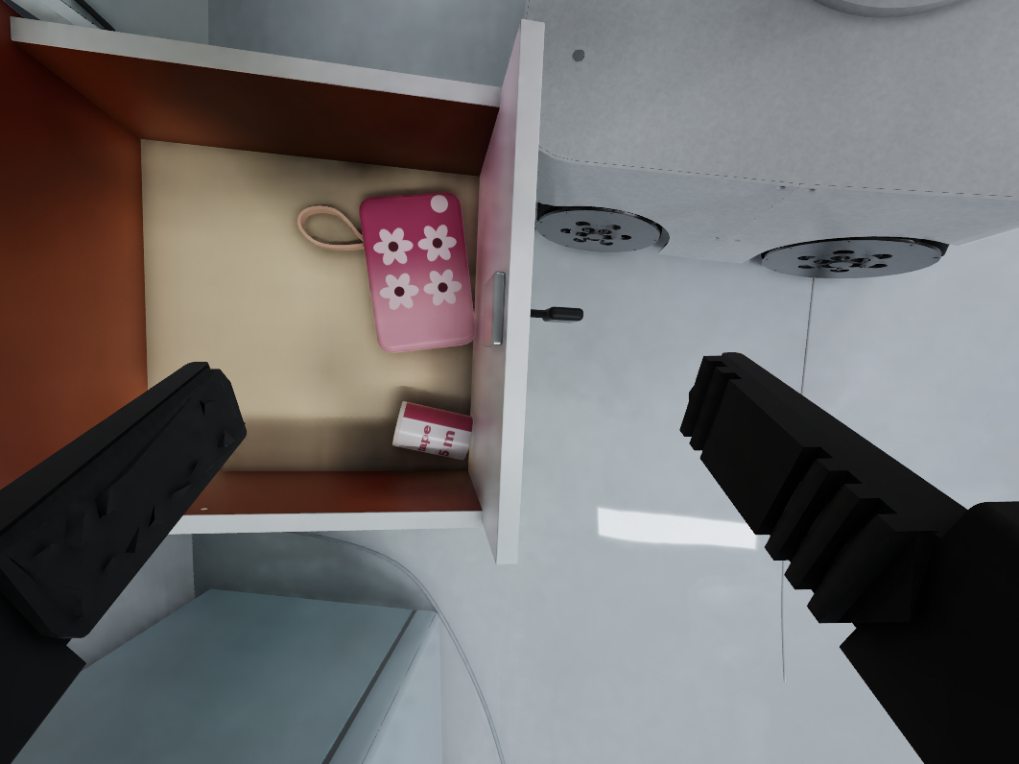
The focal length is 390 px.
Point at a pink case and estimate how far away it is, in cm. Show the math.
Position in the image: (402, 254)
Edges: (377, 196), (395, 353)
Apparent size = sqrt((395 - 377)^2 + (353 - 196)^2) = 158 px
Physical size ≈ 12.8 cm
Depth = focal length * physical size / apparent size = 390 * 12.8 / 158 = 31.6 cm
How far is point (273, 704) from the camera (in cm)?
58.0
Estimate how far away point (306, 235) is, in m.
0.331
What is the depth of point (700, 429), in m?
0.068
